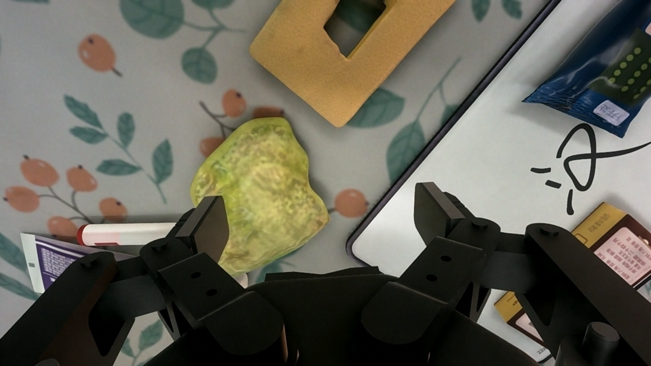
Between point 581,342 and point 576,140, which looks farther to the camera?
point 576,140

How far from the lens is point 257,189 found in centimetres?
20.8

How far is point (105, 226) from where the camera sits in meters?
0.238

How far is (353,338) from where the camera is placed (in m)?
0.068

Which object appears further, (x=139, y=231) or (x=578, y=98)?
(x=139, y=231)

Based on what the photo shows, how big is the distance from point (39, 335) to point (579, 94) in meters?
0.256

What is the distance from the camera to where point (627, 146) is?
23.4cm

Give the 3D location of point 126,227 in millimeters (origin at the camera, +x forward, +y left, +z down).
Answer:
(237, 140, 32)

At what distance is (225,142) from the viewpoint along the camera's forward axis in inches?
7.92

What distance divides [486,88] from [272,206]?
6.17 inches

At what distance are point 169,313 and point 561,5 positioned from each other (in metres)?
0.255

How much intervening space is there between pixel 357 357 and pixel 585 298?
5.4 cm

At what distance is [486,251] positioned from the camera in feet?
0.305

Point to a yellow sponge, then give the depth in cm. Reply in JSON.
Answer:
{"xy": [333, 84], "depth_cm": 18.6}

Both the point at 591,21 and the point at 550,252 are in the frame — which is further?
the point at 591,21

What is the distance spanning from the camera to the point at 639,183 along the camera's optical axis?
0.802ft

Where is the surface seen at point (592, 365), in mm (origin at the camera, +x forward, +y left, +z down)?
(67, -54, 37)

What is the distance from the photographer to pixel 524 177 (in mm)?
240
